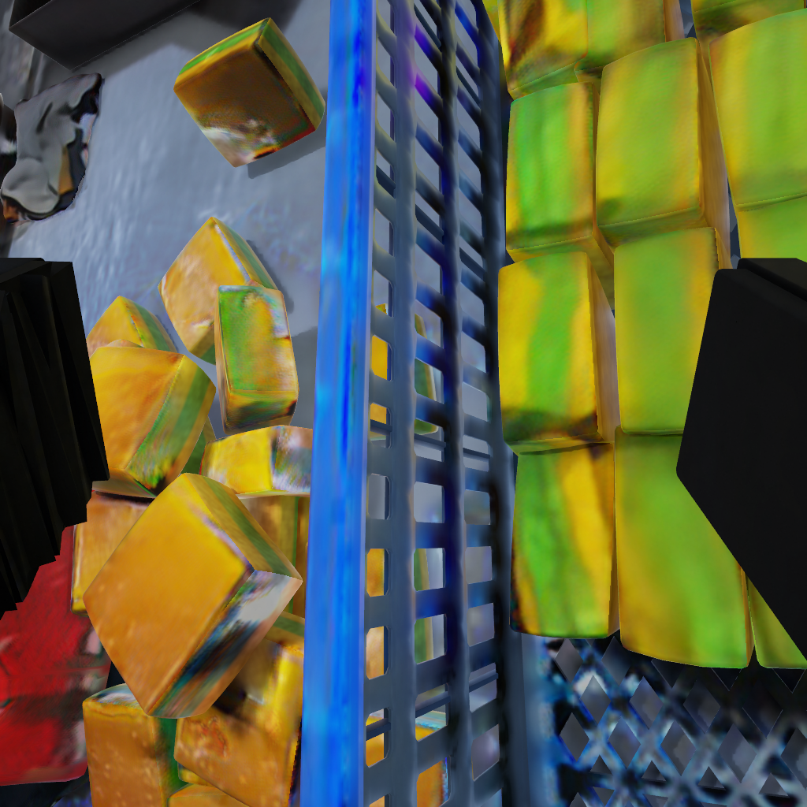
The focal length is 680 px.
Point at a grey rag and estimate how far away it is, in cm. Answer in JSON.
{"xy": [66, 116], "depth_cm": 63.4}
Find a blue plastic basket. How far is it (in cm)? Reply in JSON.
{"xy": [535, 702], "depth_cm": 30.4}
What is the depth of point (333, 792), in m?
0.192
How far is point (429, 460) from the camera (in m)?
0.263
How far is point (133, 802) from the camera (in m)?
0.379
